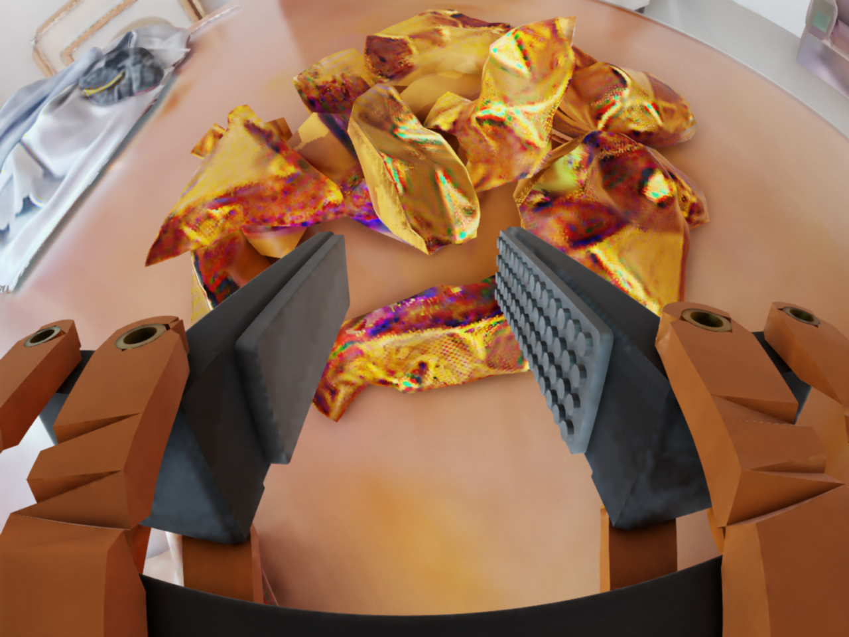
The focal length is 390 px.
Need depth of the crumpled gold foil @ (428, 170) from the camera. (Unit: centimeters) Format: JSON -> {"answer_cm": 13.6}
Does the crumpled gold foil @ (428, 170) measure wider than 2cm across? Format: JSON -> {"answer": true}
